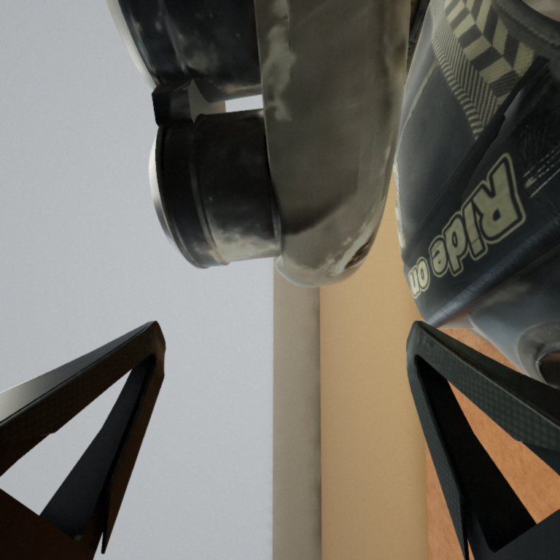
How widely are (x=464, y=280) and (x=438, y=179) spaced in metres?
0.094

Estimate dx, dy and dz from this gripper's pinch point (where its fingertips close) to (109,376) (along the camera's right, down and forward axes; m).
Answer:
(-0.048, 0.006, -0.027)

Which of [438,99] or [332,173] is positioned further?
[438,99]

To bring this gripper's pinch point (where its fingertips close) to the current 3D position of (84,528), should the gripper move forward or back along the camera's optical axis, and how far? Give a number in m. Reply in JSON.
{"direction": "back", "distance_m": 0.033}

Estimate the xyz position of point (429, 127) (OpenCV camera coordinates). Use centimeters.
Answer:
(14.9, -15.2, 26.2)

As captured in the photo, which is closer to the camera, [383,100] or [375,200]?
[383,100]

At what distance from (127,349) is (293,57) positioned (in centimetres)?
13.1

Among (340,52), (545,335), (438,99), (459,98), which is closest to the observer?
(340,52)

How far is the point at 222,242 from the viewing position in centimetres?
15.9

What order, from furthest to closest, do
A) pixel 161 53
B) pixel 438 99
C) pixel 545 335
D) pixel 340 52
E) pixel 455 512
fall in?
pixel 438 99
pixel 545 335
pixel 161 53
pixel 340 52
pixel 455 512

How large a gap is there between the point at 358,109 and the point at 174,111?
97 mm

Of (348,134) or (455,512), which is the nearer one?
(455,512)

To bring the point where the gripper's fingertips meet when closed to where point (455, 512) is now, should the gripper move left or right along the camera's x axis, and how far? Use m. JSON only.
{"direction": "right", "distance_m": 0.047}

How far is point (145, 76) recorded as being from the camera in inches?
5.95

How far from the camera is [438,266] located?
0.808ft

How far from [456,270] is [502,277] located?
3.7 cm

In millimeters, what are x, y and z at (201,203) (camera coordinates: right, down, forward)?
(-43, -42, 144)

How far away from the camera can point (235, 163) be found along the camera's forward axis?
139 millimetres

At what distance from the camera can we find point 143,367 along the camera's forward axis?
0.308 ft

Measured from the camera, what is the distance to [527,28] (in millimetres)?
159

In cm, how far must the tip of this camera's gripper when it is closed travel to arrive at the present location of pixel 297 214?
7.4

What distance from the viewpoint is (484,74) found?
0.189m

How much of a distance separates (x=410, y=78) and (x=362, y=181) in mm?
321

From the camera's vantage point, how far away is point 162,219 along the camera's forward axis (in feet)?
0.492

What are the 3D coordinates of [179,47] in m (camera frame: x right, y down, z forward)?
(-0.052, -0.121, 0.136)

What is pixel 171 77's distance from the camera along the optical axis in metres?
0.148

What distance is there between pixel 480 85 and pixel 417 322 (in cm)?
21.0
